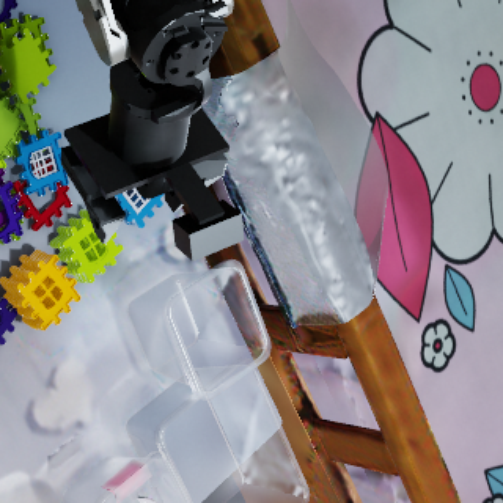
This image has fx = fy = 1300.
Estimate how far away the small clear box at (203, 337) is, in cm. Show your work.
Actual span ≈ 12.0 cm
Endpoints: (178, 273), (224, 389)
Span in pixels = sqrt((224 - 178)^2 + (389 - 273)^2) = 125 px
Depth = focal length * actual span / span in pixels = 1300 * 12.0 / 125 = 124.8 cm
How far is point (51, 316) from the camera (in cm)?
113.8
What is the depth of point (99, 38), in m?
0.83
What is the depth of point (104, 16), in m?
0.81
